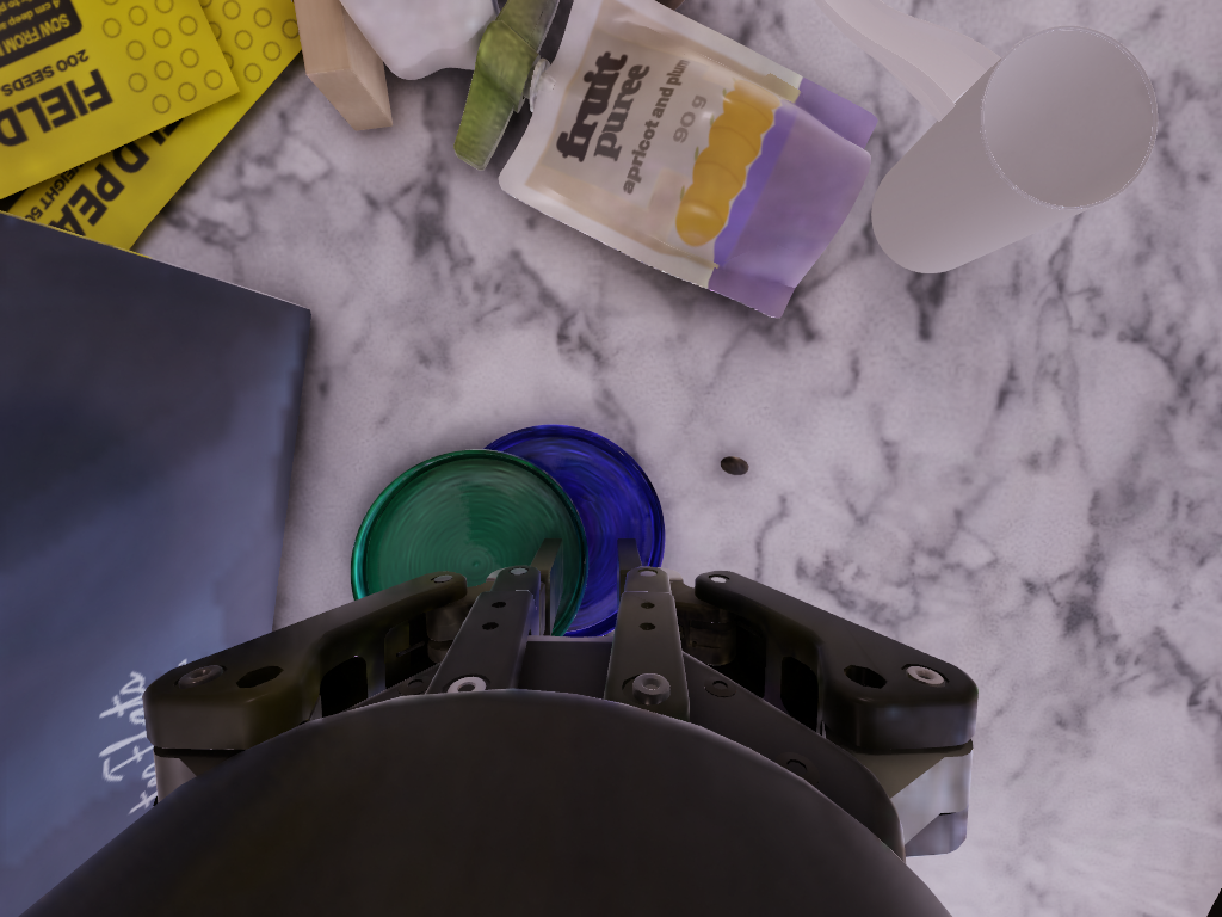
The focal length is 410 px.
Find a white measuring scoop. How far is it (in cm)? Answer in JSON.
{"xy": [1003, 161], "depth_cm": 14.6}
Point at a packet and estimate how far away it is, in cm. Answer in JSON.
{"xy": [771, 145], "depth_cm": 12.6}
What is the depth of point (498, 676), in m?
0.060
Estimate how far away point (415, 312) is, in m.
0.161
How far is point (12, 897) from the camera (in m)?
0.090
